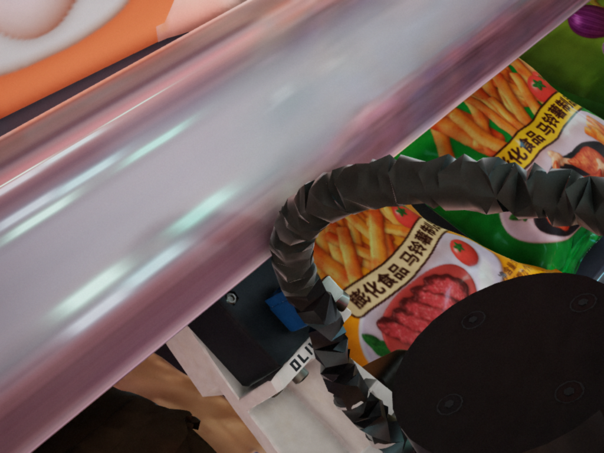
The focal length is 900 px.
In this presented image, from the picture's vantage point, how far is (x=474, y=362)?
20.4 centimetres

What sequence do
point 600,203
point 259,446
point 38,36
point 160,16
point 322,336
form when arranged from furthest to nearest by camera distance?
point 259,446
point 322,336
point 160,16
point 38,36
point 600,203

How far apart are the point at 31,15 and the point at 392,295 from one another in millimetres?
307

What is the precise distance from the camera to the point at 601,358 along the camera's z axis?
0.609ft

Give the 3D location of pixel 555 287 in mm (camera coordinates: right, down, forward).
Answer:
(59, 14, 211)

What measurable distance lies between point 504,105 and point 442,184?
1.386 ft

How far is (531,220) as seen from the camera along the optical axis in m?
0.532

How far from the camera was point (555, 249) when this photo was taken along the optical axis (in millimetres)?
528

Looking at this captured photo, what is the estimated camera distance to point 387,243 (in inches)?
19.39

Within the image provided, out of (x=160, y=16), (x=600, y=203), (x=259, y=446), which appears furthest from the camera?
(x=259, y=446)

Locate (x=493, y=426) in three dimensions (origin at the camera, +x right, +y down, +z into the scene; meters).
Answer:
(0.039, 0.041, 0.185)

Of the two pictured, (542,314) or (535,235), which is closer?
(542,314)

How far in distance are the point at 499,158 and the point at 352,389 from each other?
108mm

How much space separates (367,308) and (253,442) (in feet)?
0.292

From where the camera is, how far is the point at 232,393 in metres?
0.275

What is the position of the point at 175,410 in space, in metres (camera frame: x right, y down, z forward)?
(-0.056, 0.081, 0.398)

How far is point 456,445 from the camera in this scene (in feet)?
0.611

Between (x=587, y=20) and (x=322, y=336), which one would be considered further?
(x=587, y=20)

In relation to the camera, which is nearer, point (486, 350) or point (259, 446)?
point (486, 350)

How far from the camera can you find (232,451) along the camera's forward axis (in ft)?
1.368

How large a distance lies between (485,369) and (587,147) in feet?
1.327

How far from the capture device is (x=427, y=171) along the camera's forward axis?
0.541ft

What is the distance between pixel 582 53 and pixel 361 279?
0.286m
